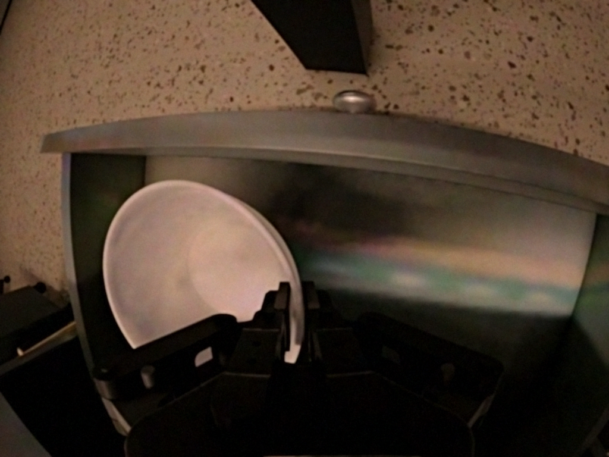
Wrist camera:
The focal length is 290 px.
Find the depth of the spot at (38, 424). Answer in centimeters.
16.6 cm.
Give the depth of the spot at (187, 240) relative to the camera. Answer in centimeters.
19.3 cm.
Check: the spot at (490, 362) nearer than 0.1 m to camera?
Yes.
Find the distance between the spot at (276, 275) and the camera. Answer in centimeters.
18.6 cm.
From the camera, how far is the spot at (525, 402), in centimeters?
21.3 cm.
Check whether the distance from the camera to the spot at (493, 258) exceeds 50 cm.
No.
